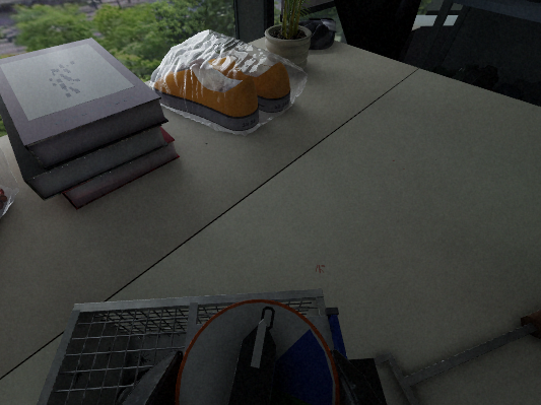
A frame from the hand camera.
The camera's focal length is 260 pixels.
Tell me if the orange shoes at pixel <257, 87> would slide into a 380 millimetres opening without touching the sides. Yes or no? yes
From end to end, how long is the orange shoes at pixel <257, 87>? approx. 267 millimetres
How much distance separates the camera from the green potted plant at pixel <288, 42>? approx. 547 millimetres
